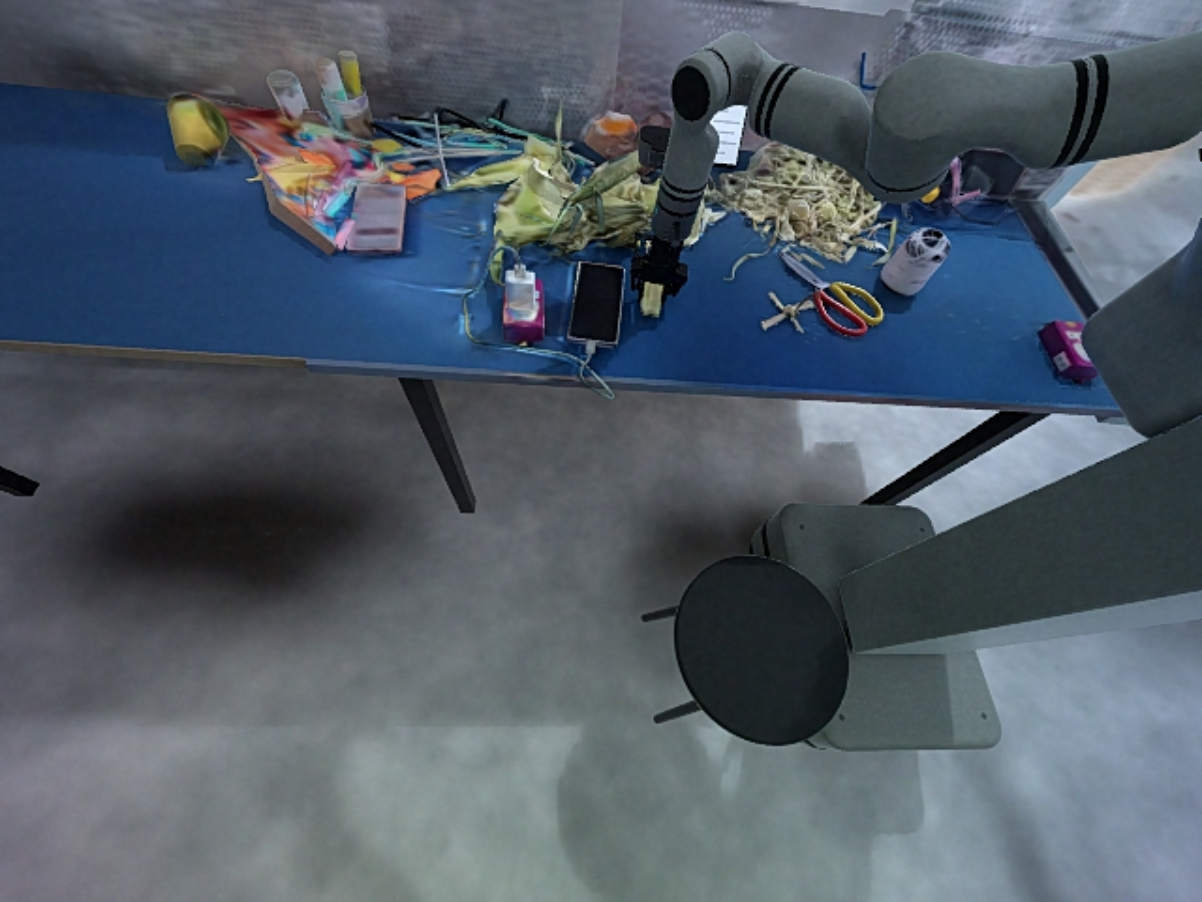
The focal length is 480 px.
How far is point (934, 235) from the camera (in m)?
0.802
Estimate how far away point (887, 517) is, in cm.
119.2
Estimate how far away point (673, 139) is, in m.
0.540
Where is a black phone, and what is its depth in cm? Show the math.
Location: (601, 314)
Opposite edges: (573, 301), (621, 308)
Size in pixels = sqrt((621 - 573)**2 + (308 - 301)**2) = 49 px
True size ~ 7.8 cm
Distance = focal length * true size / size in pixels = 480 * 7.8 / 49 = 76.4 cm
